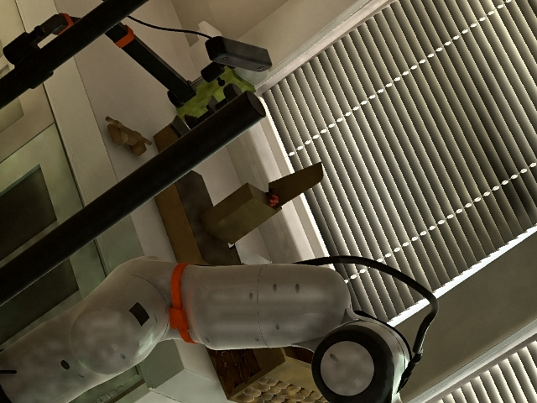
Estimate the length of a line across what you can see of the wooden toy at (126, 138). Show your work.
Real size ~ 7.9 cm
Edge pixels: (107, 127), (146, 149)
Size in the image = sqrt((146 - 107)**2 + (149 - 127)**2) = 45 px
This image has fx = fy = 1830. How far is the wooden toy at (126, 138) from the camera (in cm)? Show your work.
Depth = focal length * real size / size in the image = 1830 * 7.9 / 45 = 321.3 cm
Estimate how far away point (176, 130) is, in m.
3.153
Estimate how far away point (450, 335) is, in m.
3.049
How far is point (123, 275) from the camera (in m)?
2.432
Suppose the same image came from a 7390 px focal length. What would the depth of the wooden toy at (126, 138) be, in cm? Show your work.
Depth = focal length * real size / size in the image = 7390 * 7.9 / 45 = 1297.4 cm
